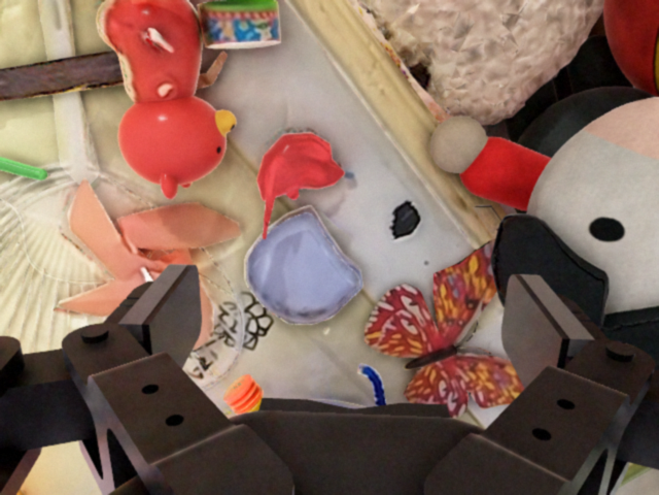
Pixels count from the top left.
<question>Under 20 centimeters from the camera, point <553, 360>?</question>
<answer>yes</answer>
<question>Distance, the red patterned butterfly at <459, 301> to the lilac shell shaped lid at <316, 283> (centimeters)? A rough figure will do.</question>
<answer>About 12 centimeters apart.</answer>
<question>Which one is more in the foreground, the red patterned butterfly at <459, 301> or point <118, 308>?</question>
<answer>Point <118, 308> is nearer the lens.</answer>
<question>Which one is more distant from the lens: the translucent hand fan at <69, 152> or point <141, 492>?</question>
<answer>the translucent hand fan at <69, 152></answer>
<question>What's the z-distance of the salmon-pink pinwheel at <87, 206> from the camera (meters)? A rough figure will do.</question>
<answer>The salmon-pink pinwheel at <87, 206> sits about 0.38 meters away.</answer>
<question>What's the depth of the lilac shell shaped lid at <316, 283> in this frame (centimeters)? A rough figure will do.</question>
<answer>The depth is 42 centimeters.</answer>
